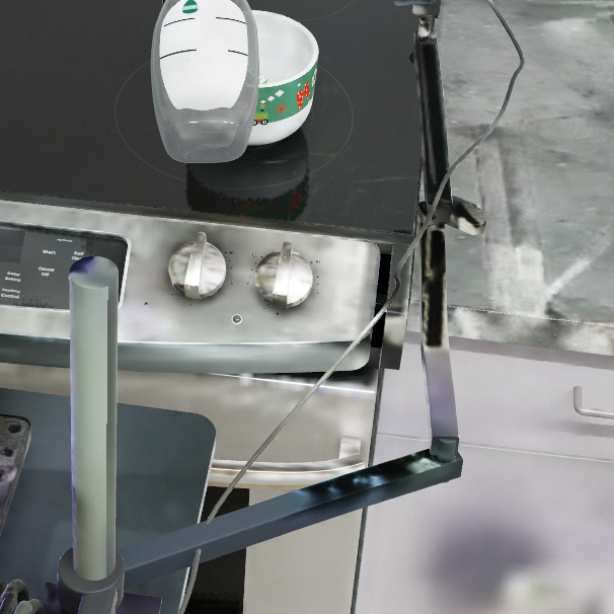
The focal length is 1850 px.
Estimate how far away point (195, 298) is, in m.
1.642
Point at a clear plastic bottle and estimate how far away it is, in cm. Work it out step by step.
Position in the image: (197, 122)
Edge pixels: (152, 49), (258, 49)
Size in the image = 258 − 152 = 106 px
Real size ≈ 8.9 cm
Distance from the camera = focal length × real size / size in the image = 1850 × 8.9 / 106 = 155.3 cm
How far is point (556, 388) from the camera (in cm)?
169.3
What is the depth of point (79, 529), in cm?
123.1
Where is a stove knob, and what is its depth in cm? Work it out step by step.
Position in the image: (199, 271)
Edge pixels: (175, 287), (219, 250)
Size in the image = √((219 − 175)² + (287 − 250)²) = 57 px
Real size ≈ 5.2 cm
Distance from the camera = focal length × real size / size in the image = 1850 × 5.2 / 57 = 168.8 cm
